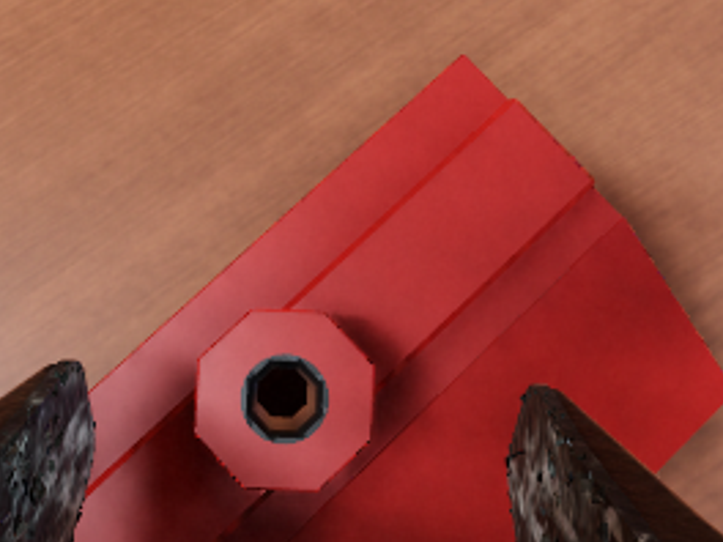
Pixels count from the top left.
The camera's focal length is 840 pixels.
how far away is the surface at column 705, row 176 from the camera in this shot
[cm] about 16 centimetres
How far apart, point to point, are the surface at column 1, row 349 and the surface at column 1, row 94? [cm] about 5 centimetres
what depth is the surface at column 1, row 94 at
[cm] about 16 centimetres
